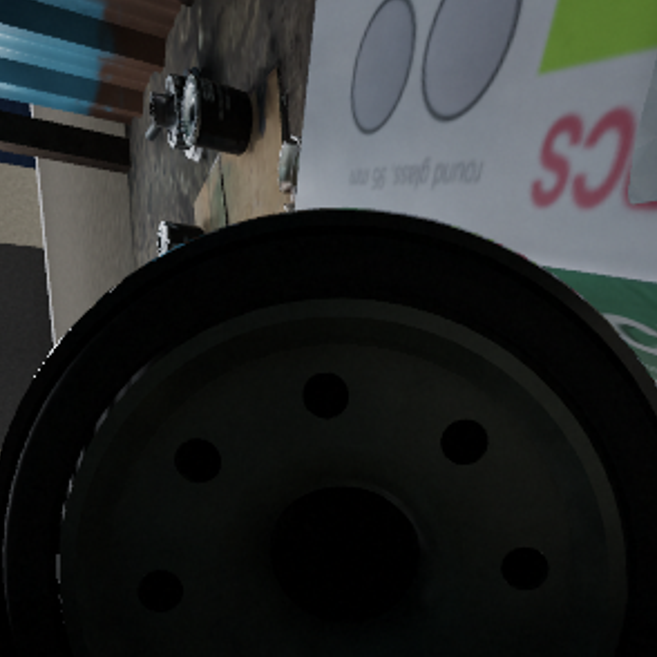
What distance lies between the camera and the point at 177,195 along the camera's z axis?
3.347ft

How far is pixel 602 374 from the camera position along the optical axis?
43mm

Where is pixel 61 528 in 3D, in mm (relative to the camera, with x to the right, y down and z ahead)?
(-24, 19, 46)

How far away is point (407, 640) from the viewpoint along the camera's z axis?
4.7 cm

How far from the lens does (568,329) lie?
1.73 inches

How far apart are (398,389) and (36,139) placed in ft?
4.80

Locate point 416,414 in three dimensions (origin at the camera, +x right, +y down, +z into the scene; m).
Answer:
(0.008, 0.009, 0.048)

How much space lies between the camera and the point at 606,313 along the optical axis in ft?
0.47

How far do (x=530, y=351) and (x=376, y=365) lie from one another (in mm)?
13

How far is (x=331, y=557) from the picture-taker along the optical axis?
0.08 metres

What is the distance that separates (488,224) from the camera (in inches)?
6.09

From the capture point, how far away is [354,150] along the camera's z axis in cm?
22.6

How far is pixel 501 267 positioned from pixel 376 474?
0.02 m

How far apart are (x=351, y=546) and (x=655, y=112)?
104 mm
